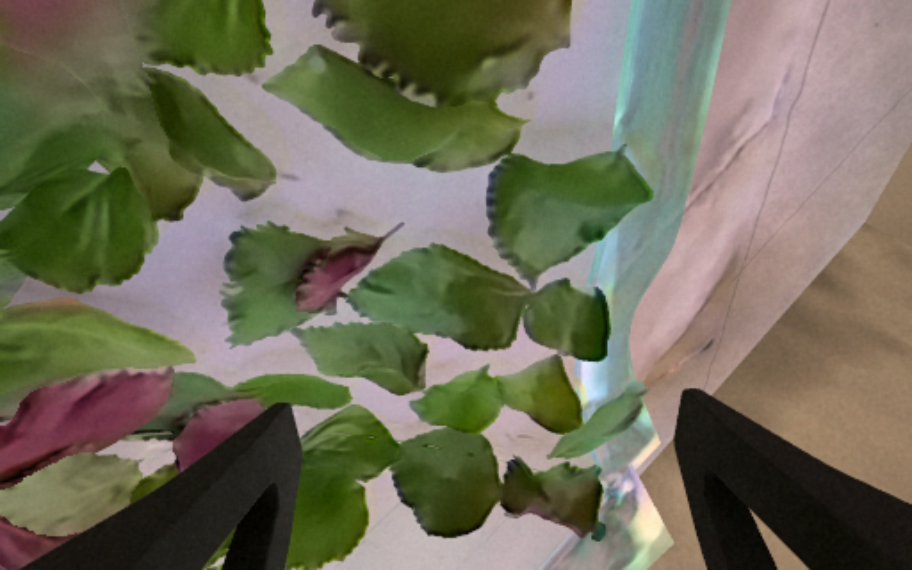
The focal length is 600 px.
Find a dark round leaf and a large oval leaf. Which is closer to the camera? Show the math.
Dark round leaf: pixel (462, 481), depth ≈ 41.3 cm
Large oval leaf: pixel (474, 303), depth ≈ 29.0 cm
Depths: 29.0 < 41.3
Closer: large oval leaf
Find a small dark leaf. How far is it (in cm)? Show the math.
Pixel: (574, 328)
Endpoints: (527, 306), (610, 330)
Apparent size = √((610 - 527)² + (330 - 306)²) = 86 px
Physical size ≈ 4.0 cm
Depth = focal length × physical size / apparent size = 600 × 4.0 / 86 = 27.9 cm
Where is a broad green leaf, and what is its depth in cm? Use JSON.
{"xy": [570, 211], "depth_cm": 23.0}
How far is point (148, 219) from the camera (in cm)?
22.3
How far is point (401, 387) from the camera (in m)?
0.35
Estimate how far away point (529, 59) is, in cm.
17.4
